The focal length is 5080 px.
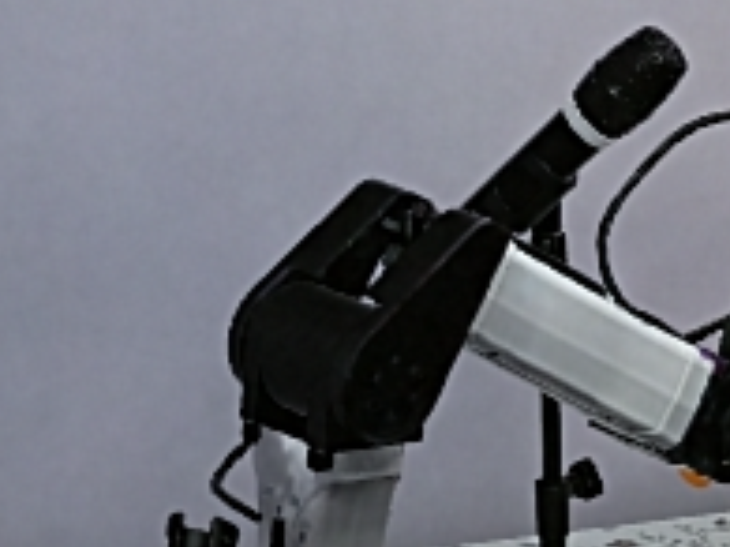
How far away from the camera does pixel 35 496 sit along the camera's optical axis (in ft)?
10.759

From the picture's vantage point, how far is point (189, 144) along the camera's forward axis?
324.3 centimetres

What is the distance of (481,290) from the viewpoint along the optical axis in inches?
96.59

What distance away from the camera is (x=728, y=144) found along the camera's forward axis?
11.006 feet

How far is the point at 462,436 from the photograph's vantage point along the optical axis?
3.357 metres

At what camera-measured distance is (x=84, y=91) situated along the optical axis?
321.2 cm

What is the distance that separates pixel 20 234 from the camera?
3226mm

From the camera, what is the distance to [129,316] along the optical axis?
3264mm

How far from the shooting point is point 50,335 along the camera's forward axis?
3.251 meters

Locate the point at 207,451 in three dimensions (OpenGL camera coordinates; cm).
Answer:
(-10.2, -11.6, -330.6)

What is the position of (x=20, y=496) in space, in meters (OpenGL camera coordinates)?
(-0.222, -0.144, -3.276)
